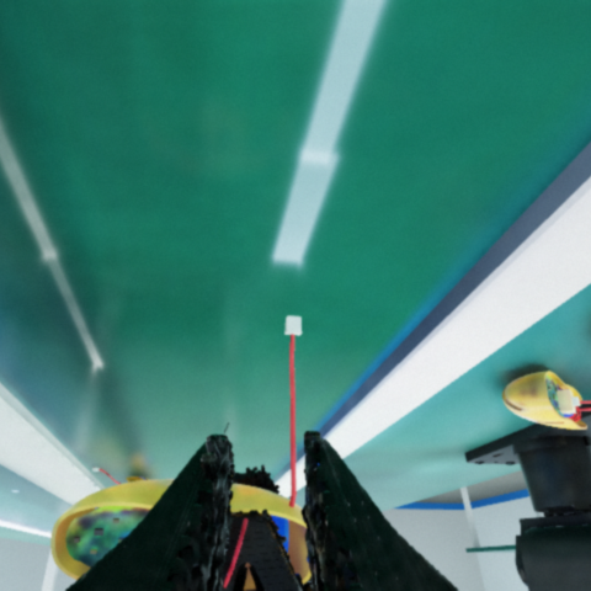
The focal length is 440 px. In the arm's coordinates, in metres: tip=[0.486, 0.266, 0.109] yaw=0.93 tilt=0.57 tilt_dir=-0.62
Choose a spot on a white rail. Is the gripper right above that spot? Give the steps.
White rail: pixel (500, 285)
Spot straight below the gripper: (264, 145)
Error right in the image ≈ 0.108 m
Error up in the image ≈ -0.071 m
Image right, in the arm's axes = (cos(yaw), sin(yaw)) = (cos(0.93), sin(0.93)) = (0.598, 0.802)
Image up, in the arm's axes = (-sin(yaw), cos(yaw)) = (-0.802, 0.598)
Move = error right * image right + error up * image up = 0.108 * (0.598, 0.802) + (-0.071) * (-0.802, 0.598) = (0.122, 0.044) m
Goal = tip + move = (0.486, 0.266) + (0.122, 0.044) = (0.608, 0.310) m
Length of the move = sqrt(0.122^2 + 0.044^2) = 0.130 m
Lined up (within 0.02 m)? 0.130 >= 0.02, so no
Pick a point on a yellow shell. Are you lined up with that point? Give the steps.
Yellow shell: pixel (521, 397)
Spot straight below the gripper: (264, 145)
Error right in the image ≈ 0.165 m
Error up in the image ≈ -0.181 m
Image right, in the arm's axes = (cos(yaw), sin(yaw)) = (cos(0.93), sin(0.93)) = (0.598, 0.802)
Image up, in the arm's axes = (-sin(yaw), cos(yaw)) = (-0.802, 0.598)
Move = error right * image right + error up * image up = 0.165 * (0.598, 0.802) + (-0.181) * (-0.802, 0.598) = (0.244, 0.024) m
Goal = tip + move = (0.486, 0.266) + (0.244, 0.024) = (0.730, 0.290) m
Length of the move = sqrt(0.244^2 + 0.024^2) = 0.245 m
Lined up (within 0.02 m)? 0.245 >= 0.02, so no
